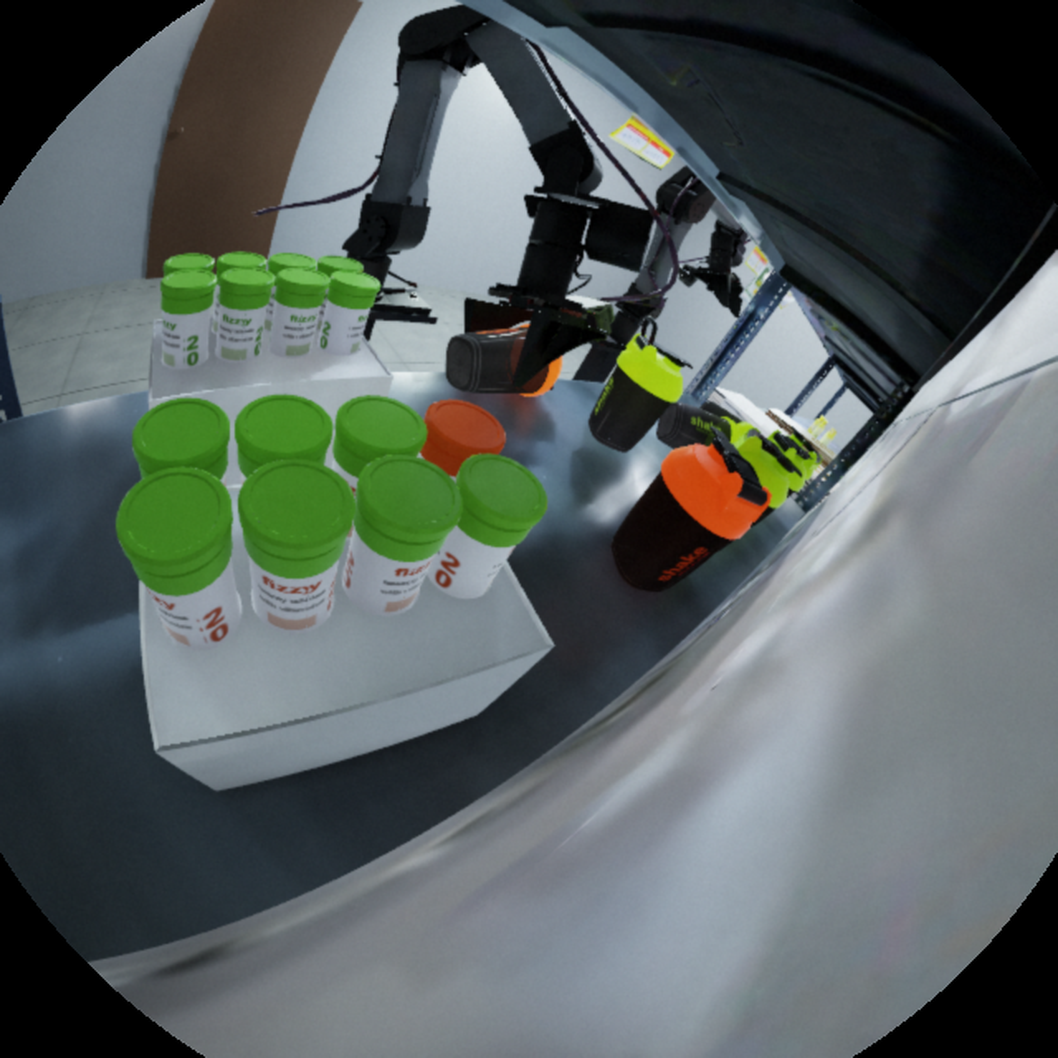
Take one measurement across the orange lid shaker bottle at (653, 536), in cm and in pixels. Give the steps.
Real size ≈ 7.3 cm
Endpoints: (628, 512), (690, 573)
Size in pixels = √((690 − 628)² + (573 − 512)²) = 87 px
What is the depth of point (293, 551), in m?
0.091
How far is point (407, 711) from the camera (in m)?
0.144
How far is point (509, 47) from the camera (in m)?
0.240
